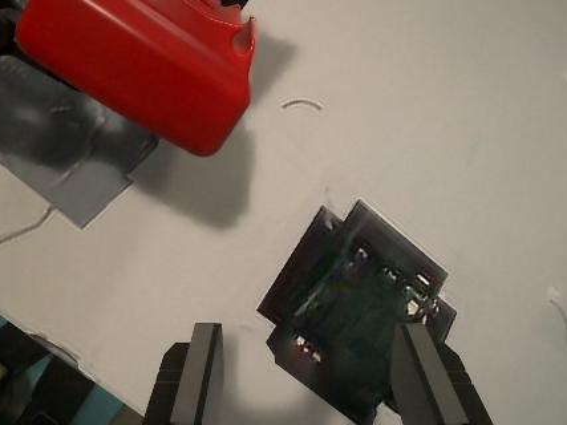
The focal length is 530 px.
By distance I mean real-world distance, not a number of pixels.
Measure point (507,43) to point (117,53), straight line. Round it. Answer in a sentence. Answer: As the crow flies, point (507,43) to point (117,53) is 47 cm.
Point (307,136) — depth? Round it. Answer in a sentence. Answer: In this image, the depth of point (307,136) is roughly 41 cm.
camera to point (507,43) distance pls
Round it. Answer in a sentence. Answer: The depth at point (507,43) is 53 cm.
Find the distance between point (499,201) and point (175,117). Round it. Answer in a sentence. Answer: A string stretched from point (499,201) to point (175,117) would measure 37 cm.
